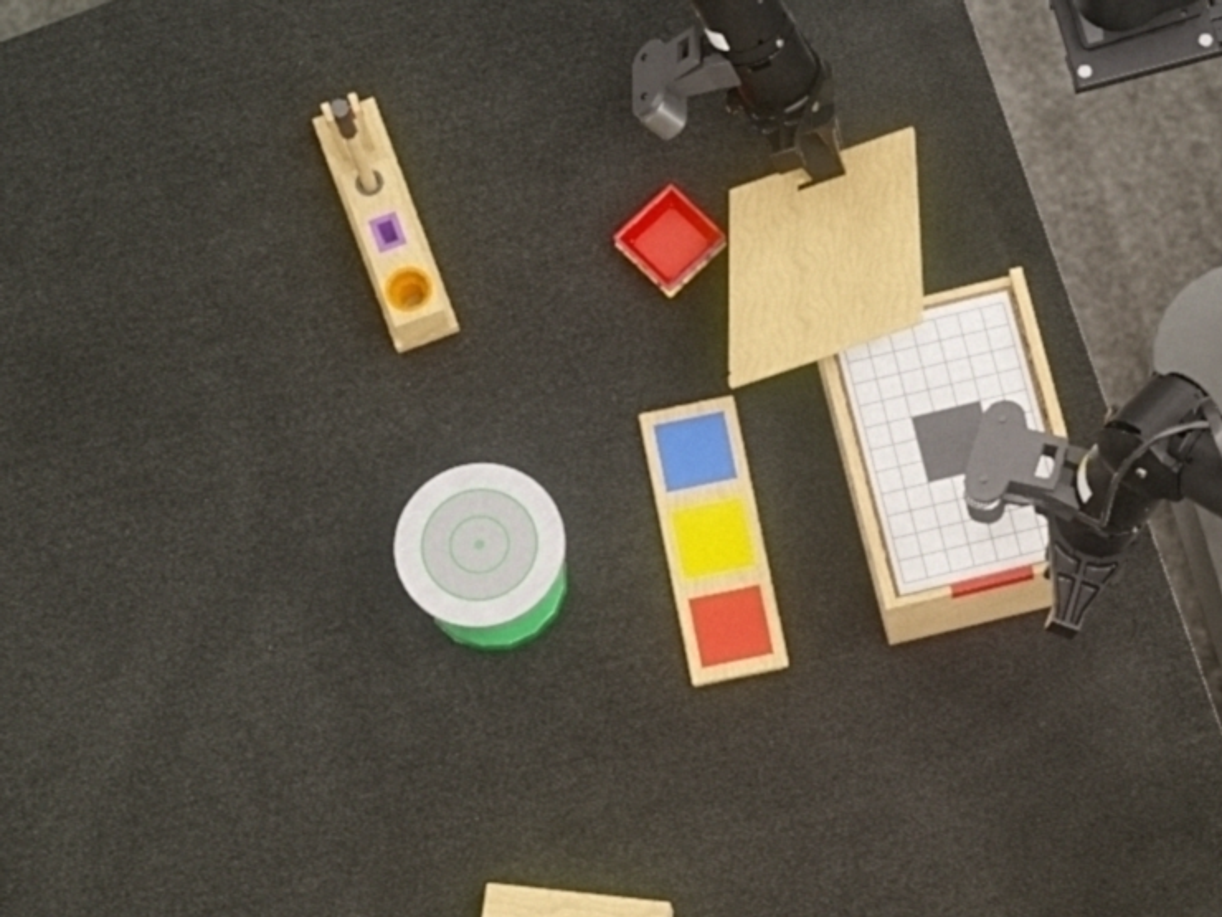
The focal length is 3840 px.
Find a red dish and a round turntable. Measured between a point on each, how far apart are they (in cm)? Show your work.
Red dish: pixel (653, 235), depth ≈ 285.5 cm
Round turntable: pixel (504, 580), depth ≈ 270.8 cm
Gap across the image ≈ 27.6 cm
Depth gap = 285.5 - 270.8 = 14.7 cm
Total distance = sqrt(gap across the image^2 + depth gap^2) = sqrt(27.6^2 + 14.7^2) = 31.3 cm
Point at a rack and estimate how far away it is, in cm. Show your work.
Pixel: (405, 258)
Edges: (353, 231), (414, 209)
Size in the image = sqrt((414 - 353)^2 + (231 - 209)^2) = 65 px
Physical size ≈ 4.8 cm
Depth = focal length * physical size / size in the image = 3840 * 4.8 / 65 = 283.6 cm
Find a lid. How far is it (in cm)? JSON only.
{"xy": [791, 273], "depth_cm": 272.3}
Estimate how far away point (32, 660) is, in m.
2.803
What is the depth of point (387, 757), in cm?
277.4
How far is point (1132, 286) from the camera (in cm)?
364.2
